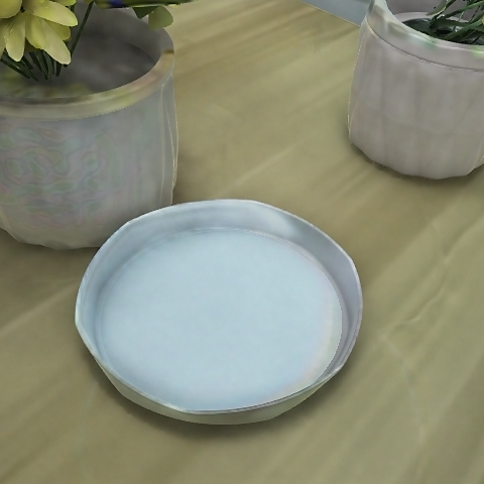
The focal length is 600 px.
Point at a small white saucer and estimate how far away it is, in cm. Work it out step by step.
Pixel: (227, 355)
Opposite edges: (75, 311), (361, 311)
Apparent span = 361 - 75 = 286 px
True span ~ 11.0 cm
Distance = focal length * true span / apparent span = 600 * 11.0 / 286 = 23.1 cm
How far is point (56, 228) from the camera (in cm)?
24.7
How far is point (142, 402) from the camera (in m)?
0.20
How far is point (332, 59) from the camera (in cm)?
42.3
